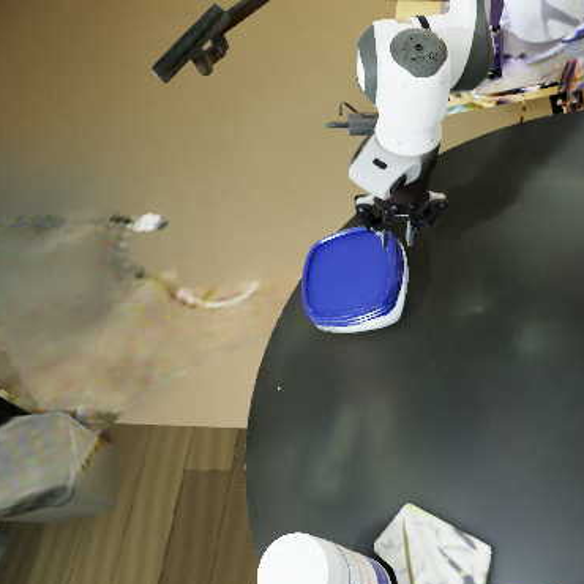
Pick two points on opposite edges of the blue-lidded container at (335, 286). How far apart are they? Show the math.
Actual size ≈ 18.1 cm
Edge pixels: (301, 276), (403, 276)
Size in the image = 403 − 301 = 102 px
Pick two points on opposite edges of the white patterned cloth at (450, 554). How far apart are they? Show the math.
Actual size ≈ 16.4 cm
Edge pixels: (378, 554), (490, 554)
Size in the image = 490 − 378 = 112 px
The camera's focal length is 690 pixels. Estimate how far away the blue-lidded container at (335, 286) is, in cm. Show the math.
Depth = focal length × actual size / size in the image = 690 × 18.1 / 102 = 122.4 cm
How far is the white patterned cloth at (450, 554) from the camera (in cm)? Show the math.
Depth = focal length × actual size / size in the image = 690 × 16.4 / 112 = 101.0 cm
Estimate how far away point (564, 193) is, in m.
1.17
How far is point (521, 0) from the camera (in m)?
1.27
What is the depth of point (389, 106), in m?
0.84
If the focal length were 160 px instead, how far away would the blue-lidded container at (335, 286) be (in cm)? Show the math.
Depth = focal length × actual size / size in the image = 160 × 18.1 / 102 = 28.4 cm
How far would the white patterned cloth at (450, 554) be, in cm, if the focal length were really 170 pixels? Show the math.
Depth = focal length × actual size / size in the image = 170 × 16.4 / 112 = 24.9 cm
